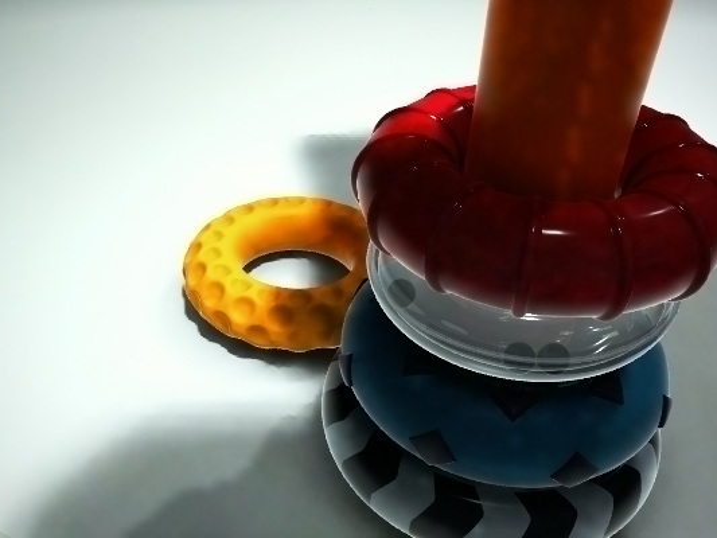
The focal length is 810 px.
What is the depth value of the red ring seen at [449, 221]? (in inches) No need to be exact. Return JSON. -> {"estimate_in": 7}
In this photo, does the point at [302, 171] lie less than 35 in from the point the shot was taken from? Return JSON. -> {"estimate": true}
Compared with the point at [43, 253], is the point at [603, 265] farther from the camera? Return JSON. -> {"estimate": false}
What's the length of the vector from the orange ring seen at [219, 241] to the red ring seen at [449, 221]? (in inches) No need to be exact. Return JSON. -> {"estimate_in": 6}
